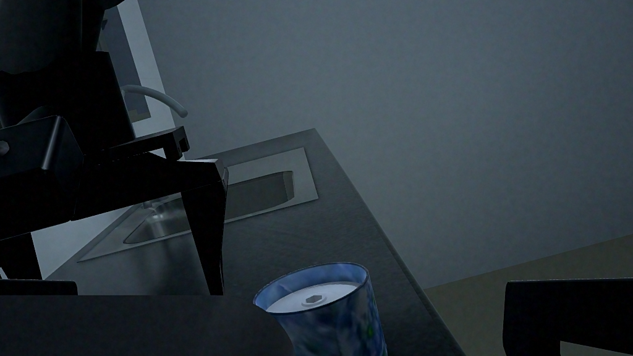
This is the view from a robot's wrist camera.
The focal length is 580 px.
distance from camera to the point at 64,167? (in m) 0.20 meters.
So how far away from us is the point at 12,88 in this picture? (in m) 0.26 meters.
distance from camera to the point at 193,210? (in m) 0.27 meters.
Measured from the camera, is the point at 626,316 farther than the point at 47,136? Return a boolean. False
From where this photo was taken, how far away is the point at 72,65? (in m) 0.26 meters.
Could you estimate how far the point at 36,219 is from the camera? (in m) 0.19 meters.
